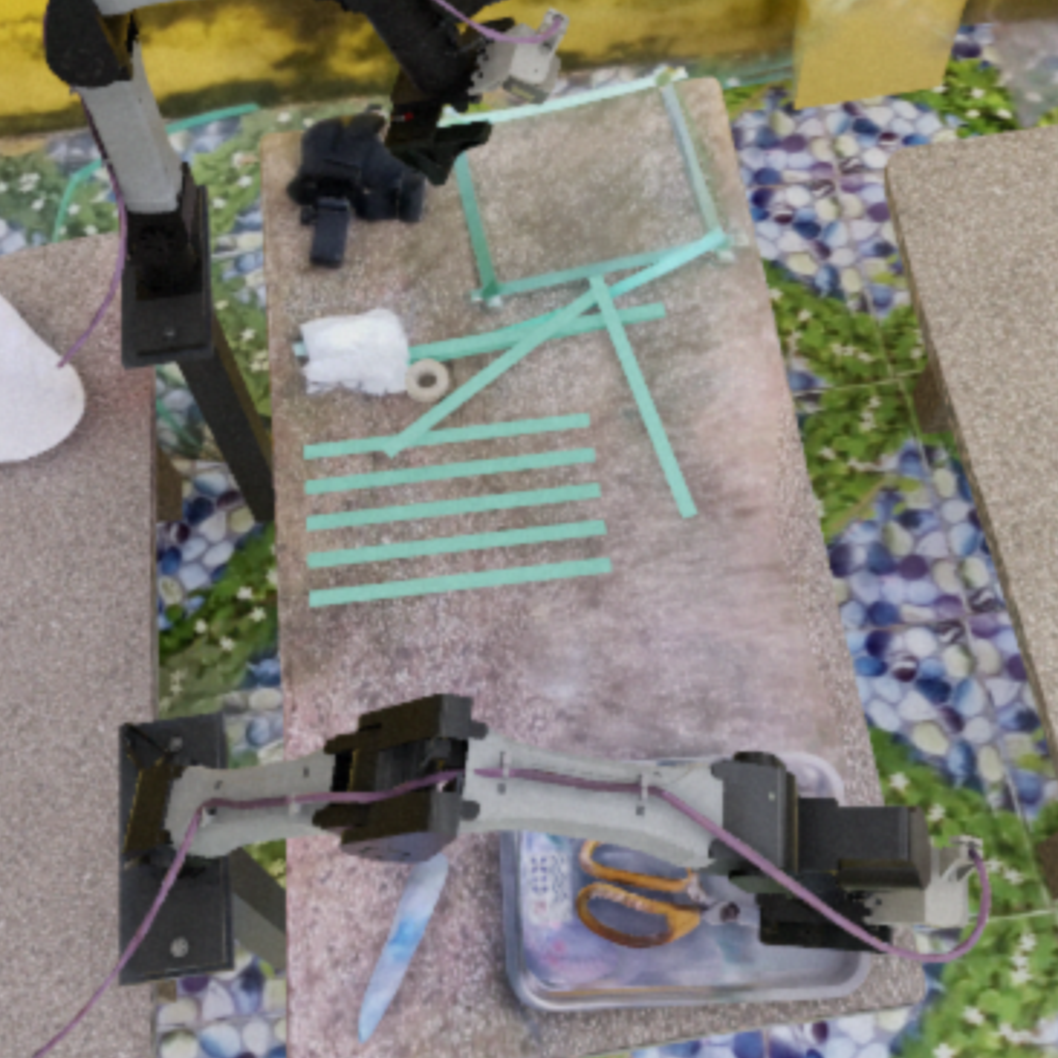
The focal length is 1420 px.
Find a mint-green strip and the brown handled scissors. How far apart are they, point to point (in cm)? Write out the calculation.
Mint-green strip: pixel (573, 565), depth ~ 136.9 cm
Brown handled scissors: pixel (677, 914), depth ~ 119.4 cm
Gap in the image plane ~ 28.5 cm
Depth gap = 136.9 - 119.4 = 17.5 cm
Total distance = sqrt(gap in the image plane**2 + depth gap**2) = sqrt(28.5**2 + 17.5**2) = 33.4 cm
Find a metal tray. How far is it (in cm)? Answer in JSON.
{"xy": [819, 975], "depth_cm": 117.8}
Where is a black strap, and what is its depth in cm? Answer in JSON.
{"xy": [365, 166], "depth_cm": 156.5}
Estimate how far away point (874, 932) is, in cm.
108.4
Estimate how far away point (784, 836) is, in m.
0.96
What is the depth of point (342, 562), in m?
1.38
